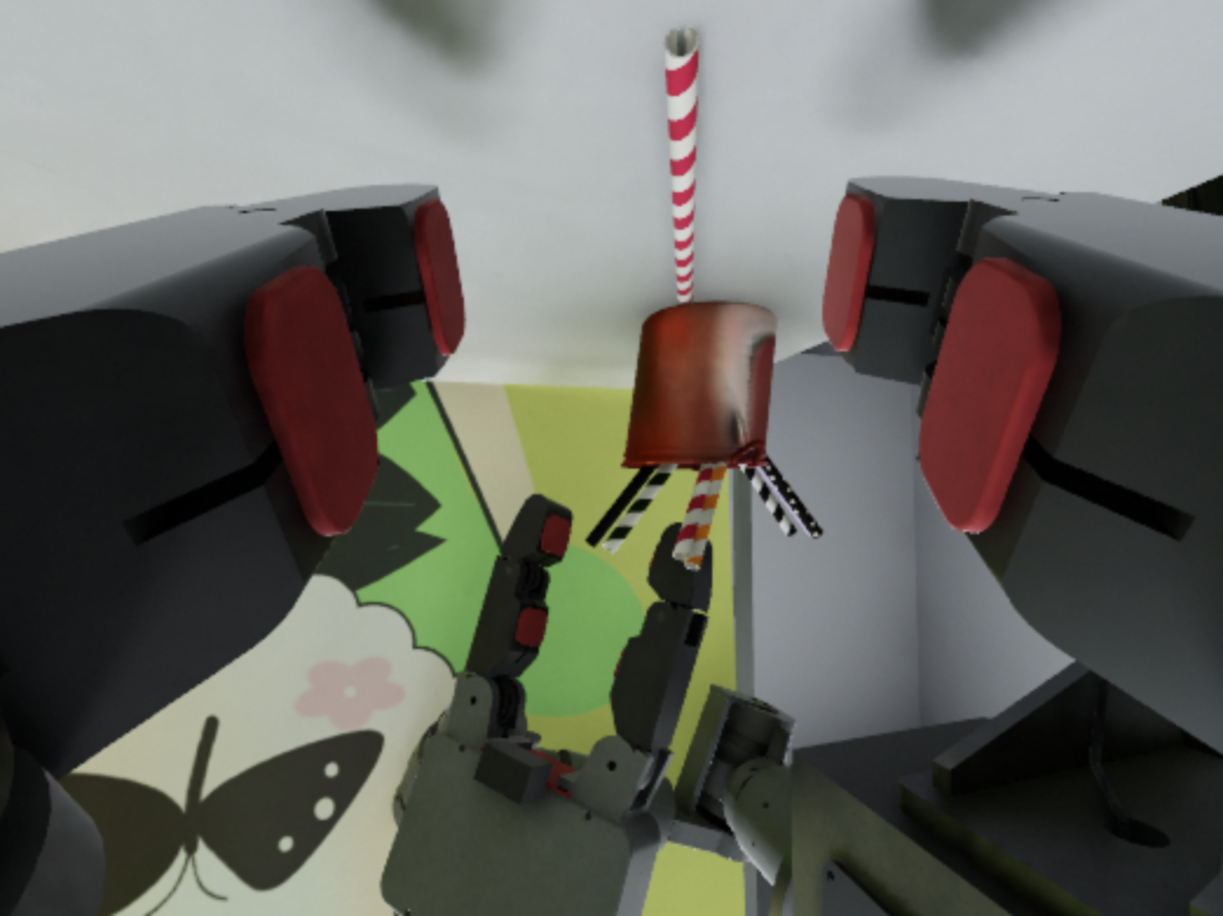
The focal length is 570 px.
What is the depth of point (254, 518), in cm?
6.5
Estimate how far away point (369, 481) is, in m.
0.09
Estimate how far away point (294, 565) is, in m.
0.07
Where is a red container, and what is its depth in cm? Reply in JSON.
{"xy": [725, 411], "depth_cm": 36.1}
